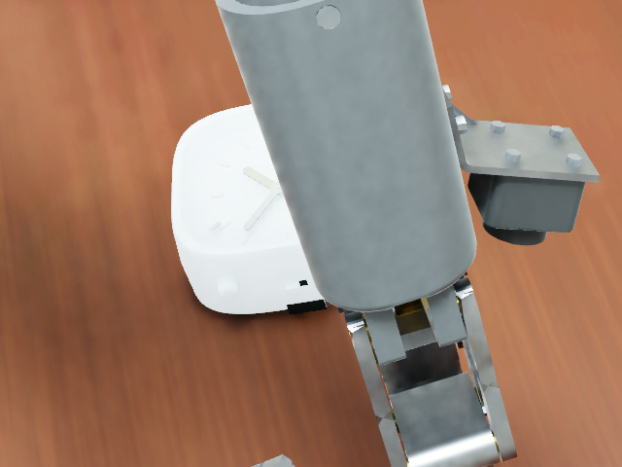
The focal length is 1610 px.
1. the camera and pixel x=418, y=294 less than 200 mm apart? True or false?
False.
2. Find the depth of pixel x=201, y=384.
629 mm.
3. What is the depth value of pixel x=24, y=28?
784 mm.
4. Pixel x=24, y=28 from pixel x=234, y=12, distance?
464 mm.
